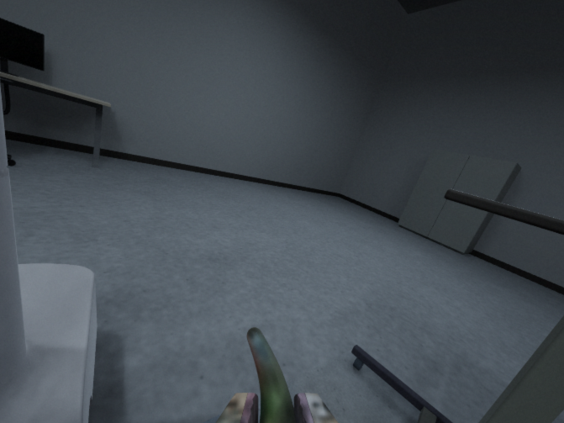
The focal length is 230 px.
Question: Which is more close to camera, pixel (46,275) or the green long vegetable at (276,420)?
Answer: The green long vegetable at (276,420).

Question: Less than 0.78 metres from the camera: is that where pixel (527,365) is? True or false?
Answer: True.

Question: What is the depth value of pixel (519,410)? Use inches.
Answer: 14.1 inches.

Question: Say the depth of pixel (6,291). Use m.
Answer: 0.300 metres.

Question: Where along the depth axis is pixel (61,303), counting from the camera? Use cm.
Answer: 53.8 centimetres.

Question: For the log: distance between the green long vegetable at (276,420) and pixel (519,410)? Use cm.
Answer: 47.2 centimetres.

